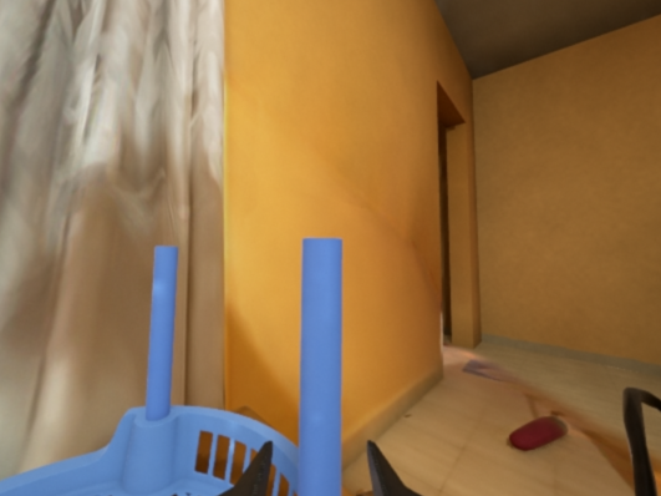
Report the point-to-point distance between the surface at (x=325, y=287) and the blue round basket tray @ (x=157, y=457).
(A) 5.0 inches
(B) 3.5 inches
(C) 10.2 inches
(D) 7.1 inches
(C) 10.2 inches
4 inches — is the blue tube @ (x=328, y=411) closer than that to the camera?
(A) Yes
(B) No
(B) No
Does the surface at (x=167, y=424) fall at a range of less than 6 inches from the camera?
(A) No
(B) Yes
(A) No
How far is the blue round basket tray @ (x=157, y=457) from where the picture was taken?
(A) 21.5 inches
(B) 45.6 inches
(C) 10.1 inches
(C) 10.1 inches
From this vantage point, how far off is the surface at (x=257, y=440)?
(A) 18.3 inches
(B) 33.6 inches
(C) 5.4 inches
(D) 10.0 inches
(D) 10.0 inches
